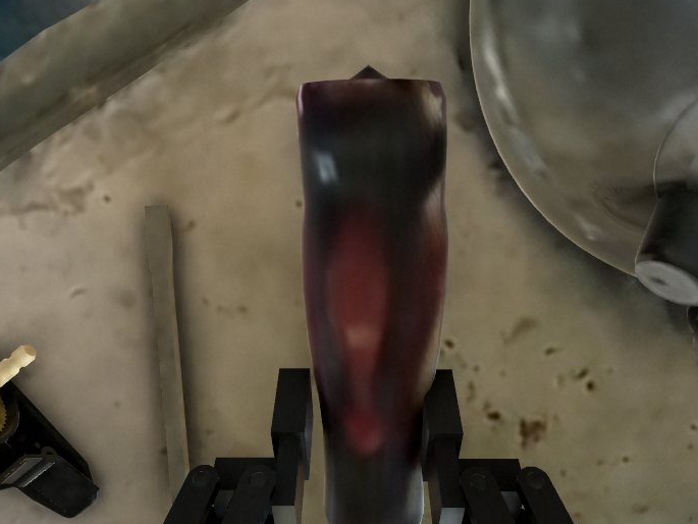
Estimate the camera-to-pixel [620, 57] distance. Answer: around 0.114 metres
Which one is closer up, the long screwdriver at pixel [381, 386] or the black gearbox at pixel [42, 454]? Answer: the long screwdriver
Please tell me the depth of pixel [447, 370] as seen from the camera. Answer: around 0.127 metres
